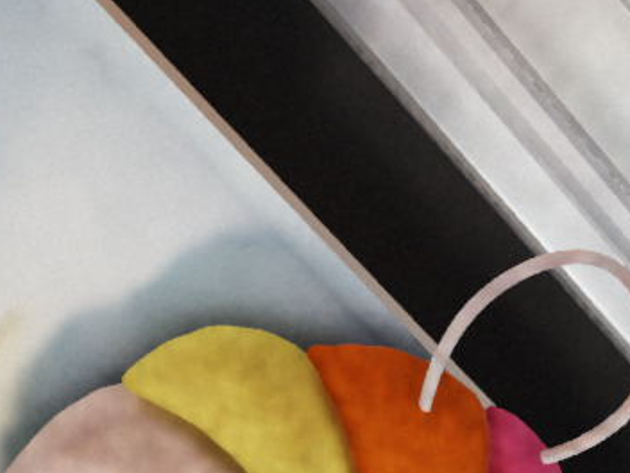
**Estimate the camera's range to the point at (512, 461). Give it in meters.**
approximately 0.099 m

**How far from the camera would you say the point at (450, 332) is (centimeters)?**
approximately 8.7 cm

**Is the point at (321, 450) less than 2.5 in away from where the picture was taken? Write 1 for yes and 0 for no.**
0

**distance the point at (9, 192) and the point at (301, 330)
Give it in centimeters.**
approximately 4.0 cm

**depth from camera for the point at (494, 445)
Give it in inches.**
approximately 3.9 in

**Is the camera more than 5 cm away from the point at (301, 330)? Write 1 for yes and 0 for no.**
1

